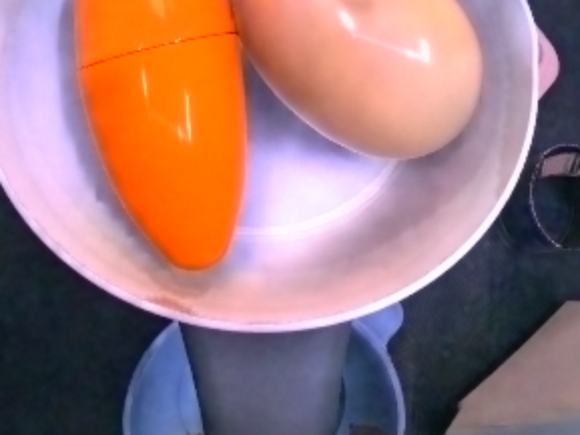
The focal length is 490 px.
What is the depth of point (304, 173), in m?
0.116
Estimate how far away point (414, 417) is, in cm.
24.1
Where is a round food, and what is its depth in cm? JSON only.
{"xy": [400, 91], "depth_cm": 8.1}
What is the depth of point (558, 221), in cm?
25.1
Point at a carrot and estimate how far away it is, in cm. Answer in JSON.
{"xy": [133, 33], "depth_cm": 8.4}
